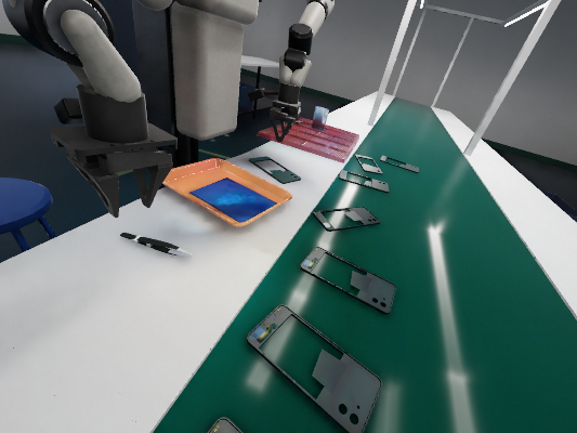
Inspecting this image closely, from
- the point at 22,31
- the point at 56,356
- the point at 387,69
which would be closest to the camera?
the point at 22,31

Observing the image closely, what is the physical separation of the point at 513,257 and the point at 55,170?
2.553 metres

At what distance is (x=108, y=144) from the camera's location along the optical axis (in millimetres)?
278

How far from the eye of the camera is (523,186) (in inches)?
44.97

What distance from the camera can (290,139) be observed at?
3.257ft

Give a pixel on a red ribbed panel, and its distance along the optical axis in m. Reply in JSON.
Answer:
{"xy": [331, 136], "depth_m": 1.149}

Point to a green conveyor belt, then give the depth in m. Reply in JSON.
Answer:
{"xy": [483, 332], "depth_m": 0.398}

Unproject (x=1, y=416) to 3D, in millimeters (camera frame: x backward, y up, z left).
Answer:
(-237, -169, 240)

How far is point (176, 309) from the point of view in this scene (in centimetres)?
34.5

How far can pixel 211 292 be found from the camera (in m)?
0.374

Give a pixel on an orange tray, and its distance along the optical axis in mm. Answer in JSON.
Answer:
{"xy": [195, 171], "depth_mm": 652}

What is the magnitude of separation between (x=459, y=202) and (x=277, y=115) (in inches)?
26.03

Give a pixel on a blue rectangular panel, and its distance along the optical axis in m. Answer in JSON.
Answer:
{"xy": [226, 197], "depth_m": 0.583}

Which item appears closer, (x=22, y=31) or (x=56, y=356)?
(x=22, y=31)

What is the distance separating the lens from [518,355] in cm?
37.3

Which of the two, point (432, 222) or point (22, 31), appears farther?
point (432, 222)

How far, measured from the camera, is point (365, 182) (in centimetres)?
82.4

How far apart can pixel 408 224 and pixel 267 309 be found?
0.452 m

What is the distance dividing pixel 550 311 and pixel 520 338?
0.472ft

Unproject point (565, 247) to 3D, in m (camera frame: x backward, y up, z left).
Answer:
(-0.698, -0.090, -0.805)

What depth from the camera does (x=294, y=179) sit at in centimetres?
72.4
